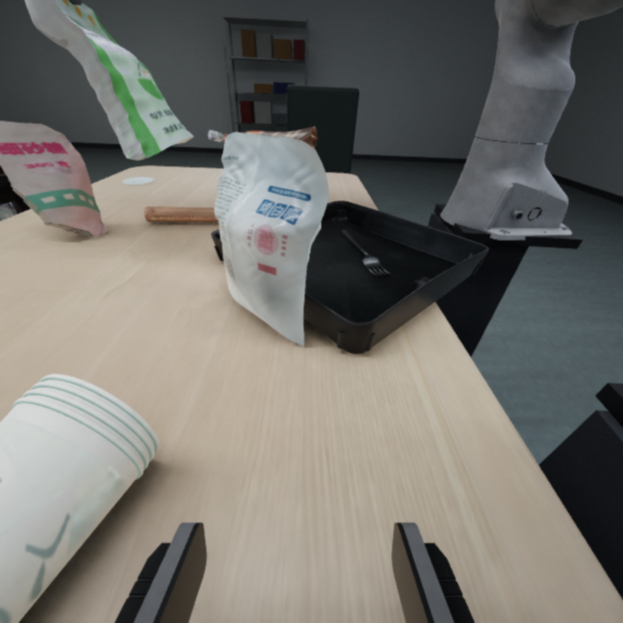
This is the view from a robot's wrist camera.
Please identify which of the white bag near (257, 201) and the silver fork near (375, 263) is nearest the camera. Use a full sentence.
When the white bag near (257, 201) and the silver fork near (375, 263) are compared by distance to the camera, the closer is the white bag.
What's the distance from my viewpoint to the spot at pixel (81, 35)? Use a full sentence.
The distance between the lens and the spot at pixel (81, 35) is 26.0 cm.
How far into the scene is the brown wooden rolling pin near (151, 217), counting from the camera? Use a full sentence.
In this image, the depth of the brown wooden rolling pin near (151, 217) is roughly 51.1 cm.
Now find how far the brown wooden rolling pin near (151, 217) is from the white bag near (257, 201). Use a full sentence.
The estimated distance from the brown wooden rolling pin near (151, 217) to the white bag near (257, 201) is 36.5 cm.
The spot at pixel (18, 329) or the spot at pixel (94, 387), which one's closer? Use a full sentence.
When the spot at pixel (94, 387) and the spot at pixel (18, 329) are compared by distance to the camera, the closer is the spot at pixel (94, 387).
